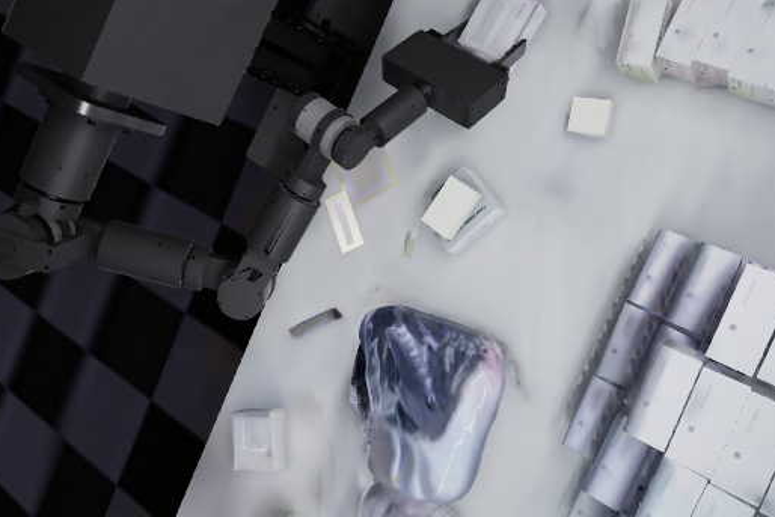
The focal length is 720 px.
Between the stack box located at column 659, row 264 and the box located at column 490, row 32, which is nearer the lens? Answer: Closer: the stack box
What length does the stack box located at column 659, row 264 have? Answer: Approximately 9.8 centimetres.
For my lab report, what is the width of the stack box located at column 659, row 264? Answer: Roughly 4.5 centimetres.
